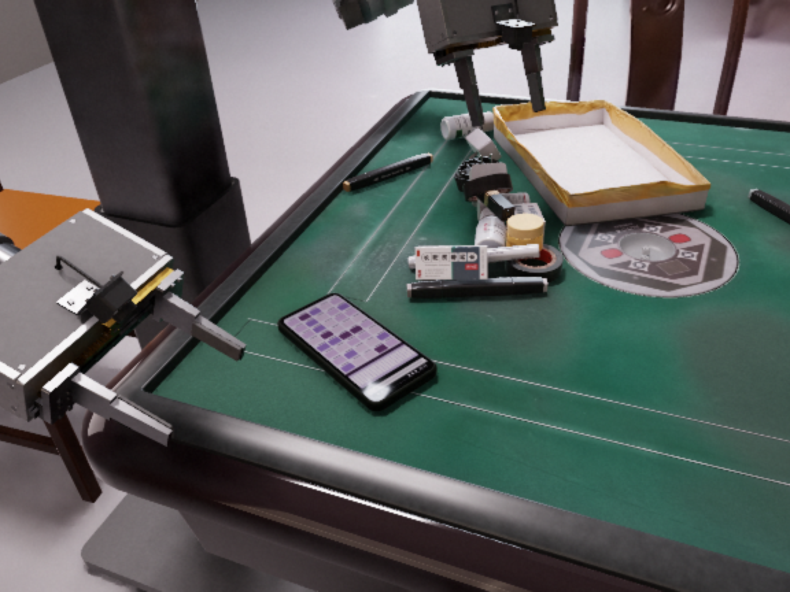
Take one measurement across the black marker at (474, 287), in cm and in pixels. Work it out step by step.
Real size ≈ 7.3 cm
Edges: (443, 289), (512, 286)
Size in pixels = √((512 - 443)² + (289 - 286)²) = 69 px
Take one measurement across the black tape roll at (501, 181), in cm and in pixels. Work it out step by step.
Real size ≈ 5.9 cm
Edges: (463, 192), (511, 180)
Size in pixels = √((511 - 463)² + (192 - 180)²) = 49 px
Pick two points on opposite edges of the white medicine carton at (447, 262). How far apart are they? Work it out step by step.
Real size ≈ 7.5 cm
Edges: (415, 262), (486, 262)
Size in pixels = 486 - 415 = 71 px
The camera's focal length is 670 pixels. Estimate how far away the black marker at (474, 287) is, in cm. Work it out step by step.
Distance = focal length × real size / size in pixels = 670 × 7.3 / 69 = 70.9 cm
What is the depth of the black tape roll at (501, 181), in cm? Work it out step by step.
Distance = focal length × real size / size in pixels = 670 × 5.9 / 49 = 80.7 cm
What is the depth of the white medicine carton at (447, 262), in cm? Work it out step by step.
Distance = focal length × real size / size in pixels = 670 × 7.5 / 71 = 70.8 cm
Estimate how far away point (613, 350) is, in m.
0.638
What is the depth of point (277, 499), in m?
0.522
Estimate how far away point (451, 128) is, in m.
1.027
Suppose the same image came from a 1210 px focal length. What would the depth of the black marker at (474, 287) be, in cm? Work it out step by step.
Distance = focal length × real size / size in pixels = 1210 × 7.3 / 69 = 128.0 cm
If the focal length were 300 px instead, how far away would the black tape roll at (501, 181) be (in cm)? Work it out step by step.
Distance = focal length × real size / size in pixels = 300 × 5.9 / 49 = 36.1 cm
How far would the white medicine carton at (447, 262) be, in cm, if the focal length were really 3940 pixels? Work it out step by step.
Distance = focal length × real size / size in pixels = 3940 × 7.5 / 71 = 416.2 cm
